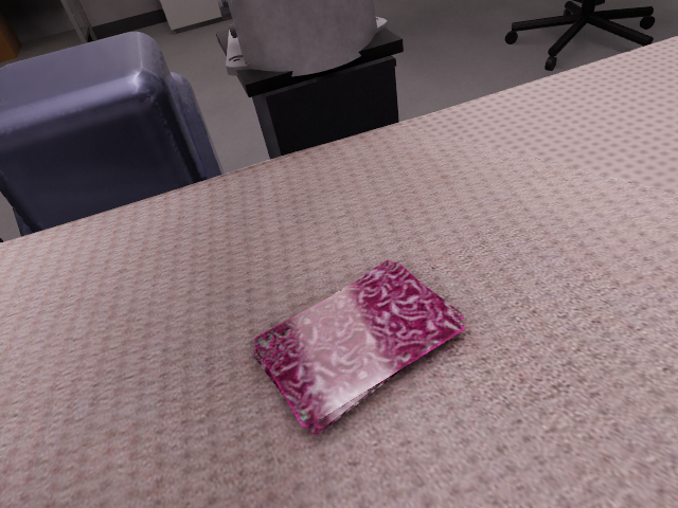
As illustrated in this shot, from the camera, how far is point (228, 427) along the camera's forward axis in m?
0.207

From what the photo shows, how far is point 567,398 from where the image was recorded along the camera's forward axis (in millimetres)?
193

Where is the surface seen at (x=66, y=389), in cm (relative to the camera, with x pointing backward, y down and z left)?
(-23.6, 6.8, 13.6)

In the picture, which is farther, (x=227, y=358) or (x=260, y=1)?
(x=260, y=1)

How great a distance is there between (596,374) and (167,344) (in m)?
0.204

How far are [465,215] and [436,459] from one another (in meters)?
0.151

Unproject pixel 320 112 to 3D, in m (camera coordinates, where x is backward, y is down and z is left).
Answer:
(-0.498, -0.149, 0.020)

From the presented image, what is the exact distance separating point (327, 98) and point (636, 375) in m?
0.388

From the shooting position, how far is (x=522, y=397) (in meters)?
0.196

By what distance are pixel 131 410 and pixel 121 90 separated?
37.6 cm

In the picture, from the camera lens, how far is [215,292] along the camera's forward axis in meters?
0.271

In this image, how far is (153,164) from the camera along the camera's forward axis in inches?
20.95

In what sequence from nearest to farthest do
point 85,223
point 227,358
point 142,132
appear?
point 227,358
point 85,223
point 142,132

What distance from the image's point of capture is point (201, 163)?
594 mm

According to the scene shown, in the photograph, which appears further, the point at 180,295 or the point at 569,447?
the point at 180,295

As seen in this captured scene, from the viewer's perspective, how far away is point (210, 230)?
1.036ft

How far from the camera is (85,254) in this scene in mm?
317
